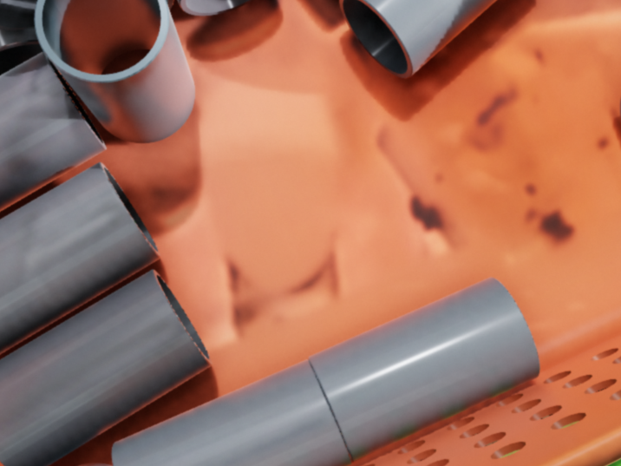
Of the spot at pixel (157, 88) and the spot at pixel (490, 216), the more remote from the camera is the spot at pixel (490, 216).
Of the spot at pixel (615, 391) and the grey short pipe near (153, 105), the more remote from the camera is the grey short pipe near (153, 105).
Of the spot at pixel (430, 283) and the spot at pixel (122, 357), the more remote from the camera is the spot at pixel (430, 283).
